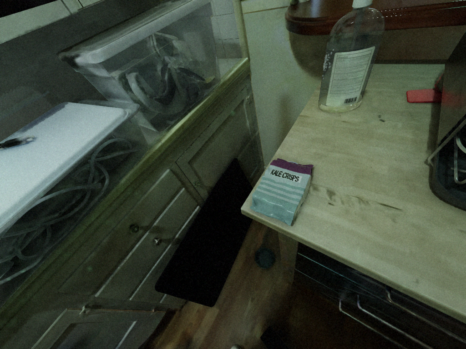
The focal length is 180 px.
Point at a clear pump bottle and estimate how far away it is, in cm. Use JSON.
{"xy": [341, 84], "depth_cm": 41.5}
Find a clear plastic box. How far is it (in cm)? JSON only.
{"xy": [150, 71], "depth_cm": 51.1}
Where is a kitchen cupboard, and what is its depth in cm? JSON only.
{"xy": [239, 131], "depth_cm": 103.2}
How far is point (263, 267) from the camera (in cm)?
109.8
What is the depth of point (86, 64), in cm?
47.7
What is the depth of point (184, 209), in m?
0.819
